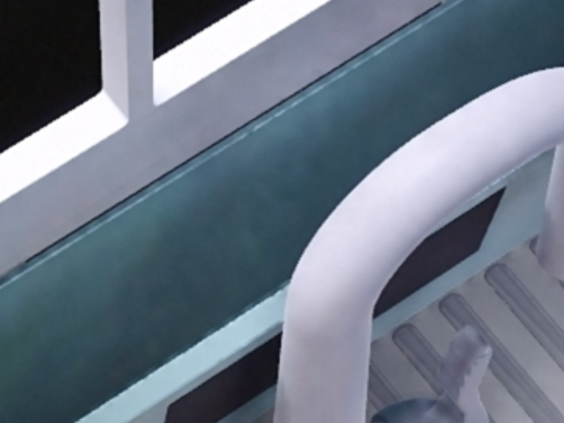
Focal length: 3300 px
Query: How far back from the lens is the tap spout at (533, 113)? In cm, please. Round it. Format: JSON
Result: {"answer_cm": 80}
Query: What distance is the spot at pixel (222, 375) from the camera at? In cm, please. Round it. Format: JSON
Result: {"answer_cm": 88}
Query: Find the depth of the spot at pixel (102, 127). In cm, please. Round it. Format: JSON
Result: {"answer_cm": 83}
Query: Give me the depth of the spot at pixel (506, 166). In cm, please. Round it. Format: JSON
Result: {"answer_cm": 80}
